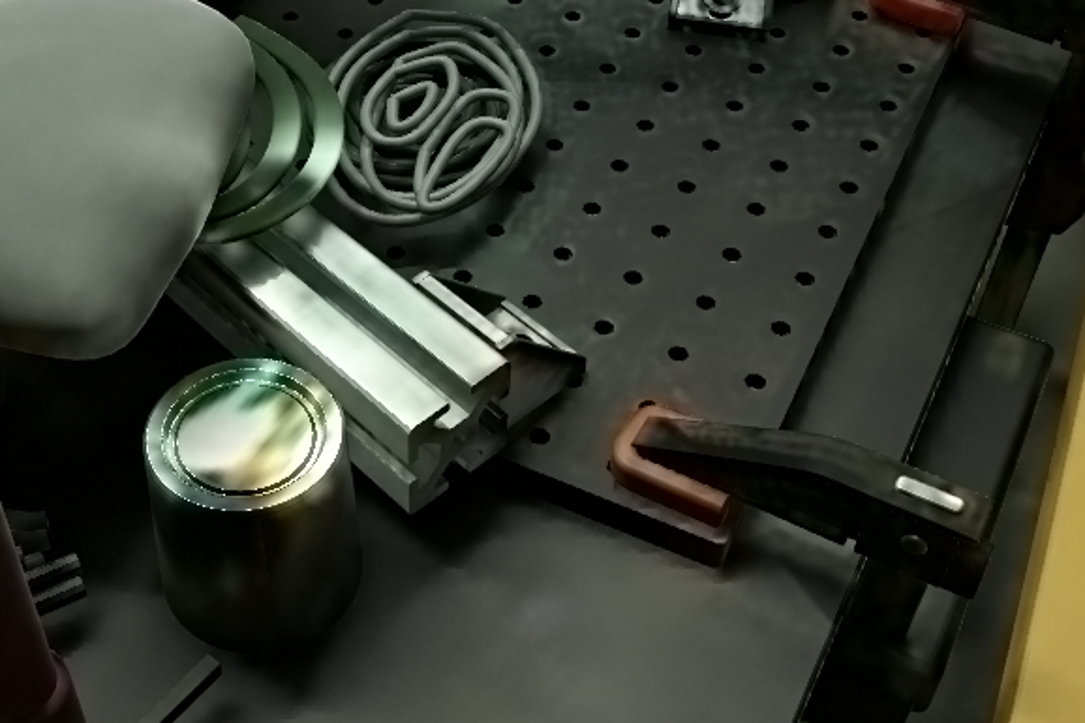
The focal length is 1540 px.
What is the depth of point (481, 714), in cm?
41.7
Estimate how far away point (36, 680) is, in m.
0.332
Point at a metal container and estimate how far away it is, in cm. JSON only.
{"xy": [278, 462], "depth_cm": 40.2}
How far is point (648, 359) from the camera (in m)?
0.488
